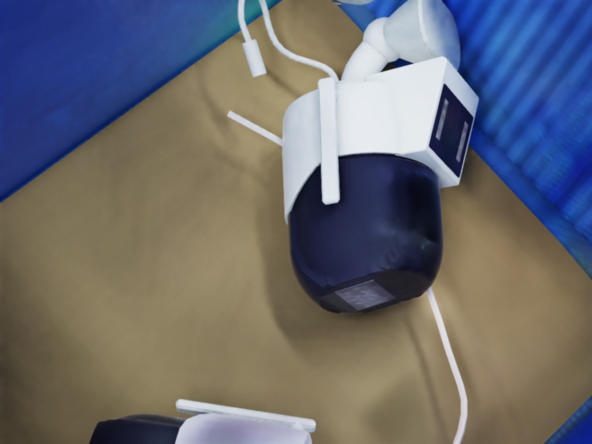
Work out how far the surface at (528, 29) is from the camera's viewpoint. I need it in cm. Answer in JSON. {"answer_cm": 154}
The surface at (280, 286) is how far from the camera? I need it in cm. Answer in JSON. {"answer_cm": 158}
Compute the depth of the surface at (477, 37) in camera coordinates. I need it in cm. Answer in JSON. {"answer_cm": 160}
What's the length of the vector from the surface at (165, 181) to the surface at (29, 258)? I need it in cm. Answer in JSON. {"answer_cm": 14}
